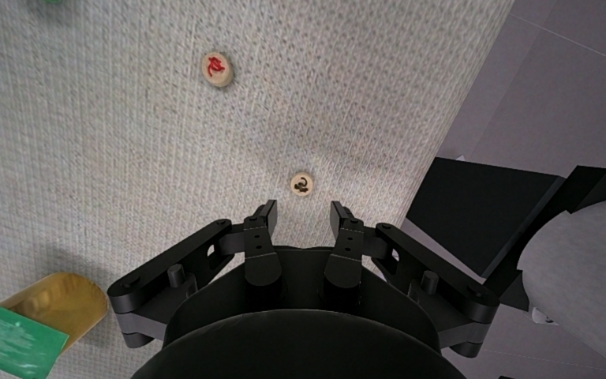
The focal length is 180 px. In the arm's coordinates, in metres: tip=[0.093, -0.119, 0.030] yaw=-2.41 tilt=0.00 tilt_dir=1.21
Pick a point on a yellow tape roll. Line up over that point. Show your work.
Yellow tape roll: at (61, 295)
Spot straight below the gripper: (304, 196)
Gap right in the image ≈ -0.282 m
Gap up in the image ≈ -0.121 m
Image right, in the arm's axes = (cos(yaw), sin(yaw)) = (cos(-2.41), sin(-2.41)) = (-0.744, -0.668)
Image up, in the arm's axes = (-sin(yaw), cos(yaw)) = (0.668, -0.744)
Move = gap right × image right + gap up × image up = -0.282 × (-0.744, -0.668) + (-0.121) × (0.668, -0.744) = (0.129, 0.278) m
Target = tip + move = (0.093, -0.119) + (0.129, 0.278) = (0.222, 0.159) m
Distance to move = √(0.129² + 0.278²) = 0.306 m
Lined up before moving (within 0.02 m)? 0.306 ≥ 0.02, so no
